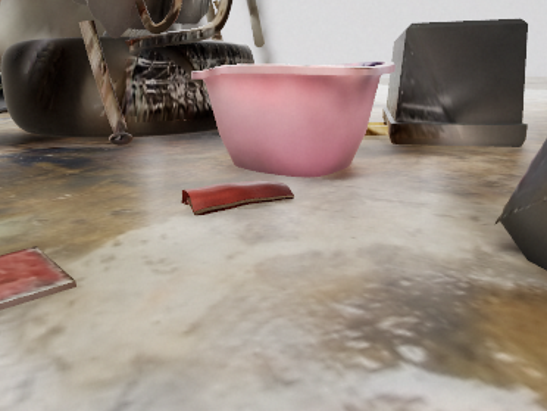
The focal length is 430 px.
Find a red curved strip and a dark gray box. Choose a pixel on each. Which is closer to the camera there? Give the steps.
Red curved strip: at (213, 202), depth ≈ 36.8 cm
Dark gray box: at (478, 99), depth ≈ 65.9 cm
Comparison: 36.8 < 65.9
Answer: red curved strip
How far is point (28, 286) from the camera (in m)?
0.237
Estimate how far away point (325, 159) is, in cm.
48.1
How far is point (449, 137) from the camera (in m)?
0.674
